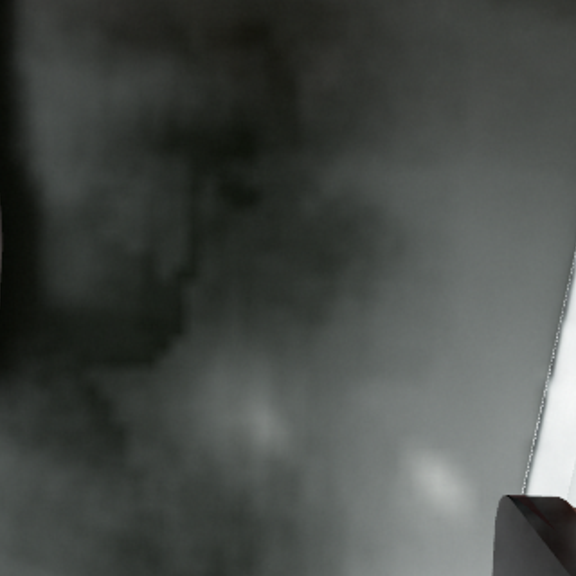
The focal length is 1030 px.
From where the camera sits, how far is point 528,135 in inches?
7.37

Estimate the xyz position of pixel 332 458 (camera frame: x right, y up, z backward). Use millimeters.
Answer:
(8, -32, -193)

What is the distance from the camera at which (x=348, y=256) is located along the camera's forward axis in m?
0.187

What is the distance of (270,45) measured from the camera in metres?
0.181

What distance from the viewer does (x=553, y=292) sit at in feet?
0.628

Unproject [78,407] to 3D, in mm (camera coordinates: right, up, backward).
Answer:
(-39, -22, -187)

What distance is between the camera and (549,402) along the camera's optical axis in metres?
0.193

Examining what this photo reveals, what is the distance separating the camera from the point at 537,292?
7.53 inches

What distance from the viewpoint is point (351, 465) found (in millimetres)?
193

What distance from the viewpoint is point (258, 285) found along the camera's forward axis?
0.187 m

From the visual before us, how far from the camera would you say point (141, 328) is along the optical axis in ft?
0.611

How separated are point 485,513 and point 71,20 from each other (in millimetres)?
118

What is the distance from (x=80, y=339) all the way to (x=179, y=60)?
0.174 feet

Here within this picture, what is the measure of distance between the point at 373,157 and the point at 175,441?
0.063 metres

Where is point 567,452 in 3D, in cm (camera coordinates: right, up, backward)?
(5.2, -3.1, -19.5)
